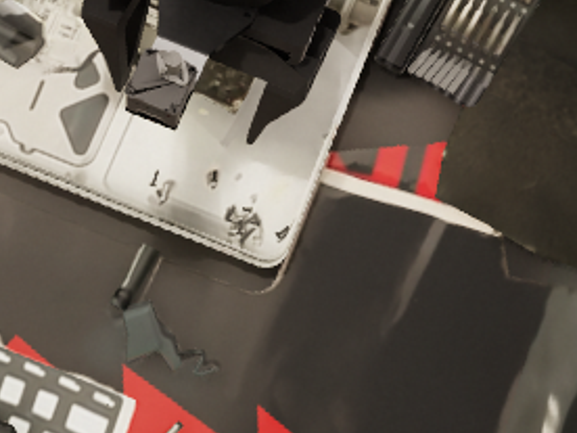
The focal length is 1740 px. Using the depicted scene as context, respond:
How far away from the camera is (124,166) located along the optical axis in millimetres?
917

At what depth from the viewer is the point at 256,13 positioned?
2.685 ft

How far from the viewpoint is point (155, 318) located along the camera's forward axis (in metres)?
0.911

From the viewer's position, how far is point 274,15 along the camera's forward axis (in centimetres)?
82.5

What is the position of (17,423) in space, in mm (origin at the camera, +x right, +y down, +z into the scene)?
(-140, 107, 896)

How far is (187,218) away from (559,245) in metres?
0.198

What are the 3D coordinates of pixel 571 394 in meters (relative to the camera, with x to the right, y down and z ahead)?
(0.149, 0.093, 0.917)

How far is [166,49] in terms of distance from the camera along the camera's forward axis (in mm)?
793

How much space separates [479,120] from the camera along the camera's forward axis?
3.084 ft

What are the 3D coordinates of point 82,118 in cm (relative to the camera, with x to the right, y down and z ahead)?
(-10.9, -5.2, 92.1)

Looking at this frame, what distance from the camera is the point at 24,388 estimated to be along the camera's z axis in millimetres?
900

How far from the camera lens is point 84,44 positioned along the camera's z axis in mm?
930

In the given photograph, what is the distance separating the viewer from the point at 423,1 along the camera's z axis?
3.105ft
